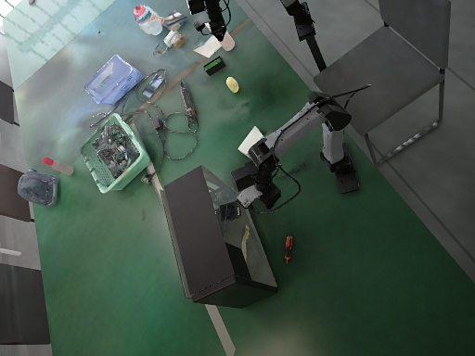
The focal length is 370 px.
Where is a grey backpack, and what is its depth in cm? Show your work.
Pixel: (31, 187)
Edge pixels: (34, 203), (42, 173)
Apparent size = √((42 - 34)² + (203 - 173)²) = 31 px
Real size ≈ 16.7 cm
Depth = focal length × real size / apparent size = 370 × 16.7 / 31 = 199.3 cm
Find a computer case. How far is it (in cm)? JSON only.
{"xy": [234, 279], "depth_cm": 109.0}
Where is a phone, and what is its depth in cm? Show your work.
Pixel: (152, 85)
Edge pixels: (145, 96), (161, 76)
Apparent size = √((161 - 145)² + (96 - 76)²) = 26 px
Real size ≈ 14.1 cm
Depth = focal length × real size / apparent size = 370 × 14.1 / 26 = 200.7 cm
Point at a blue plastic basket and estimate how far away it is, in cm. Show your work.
Pixel: (123, 80)
Edge pixels: (94, 100), (130, 65)
Apparent size = √((130 - 94)² + (100 - 65)²) = 50 px
Real size ≈ 28.9 cm
Depth = focal length × real size / apparent size = 370 × 28.9 / 50 = 213.9 cm
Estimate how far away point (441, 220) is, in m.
1.910
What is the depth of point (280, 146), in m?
1.071
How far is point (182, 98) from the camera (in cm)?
195.4
